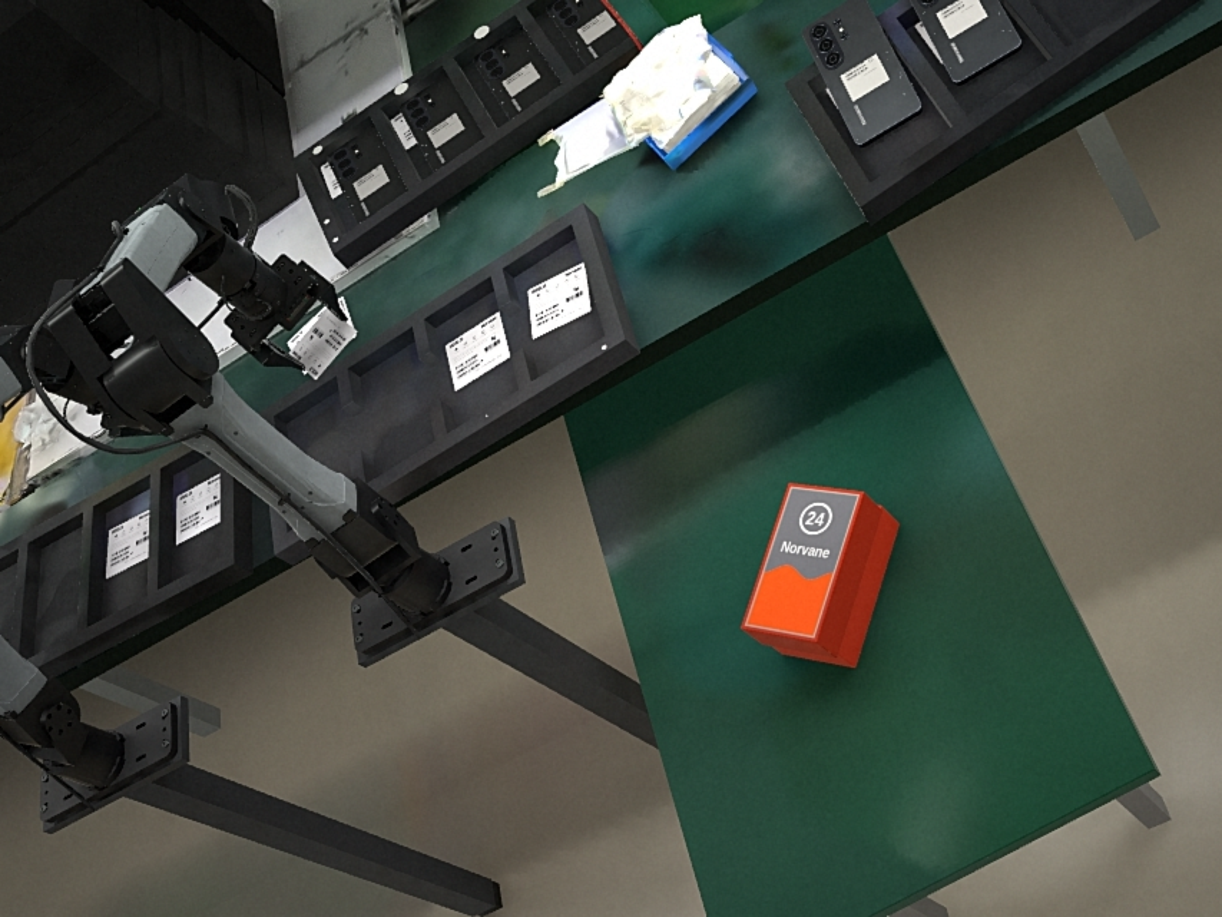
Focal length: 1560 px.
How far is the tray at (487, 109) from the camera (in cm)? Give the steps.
Actual span ≈ 38.8 cm
Edge pixels: (315, 216), (568, 41)
Span in pixels = √((568 − 315)² + (216 − 41)²) = 308 px
Depth = focal length × actual span ÷ span in pixels = 1560 × 38.8 ÷ 308 = 196.5 cm
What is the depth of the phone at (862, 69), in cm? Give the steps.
Actual span ≈ 7.9 cm
Edge pixels: (828, 88), (895, 53)
Span in pixels = √((895 − 828)² + (88 − 53)²) = 76 px
Depth = focal length × actual span ÷ span in pixels = 1560 × 7.9 ÷ 76 = 162.2 cm
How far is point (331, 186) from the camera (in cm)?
201.7
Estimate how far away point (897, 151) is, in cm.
160.8
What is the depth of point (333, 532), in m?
1.526
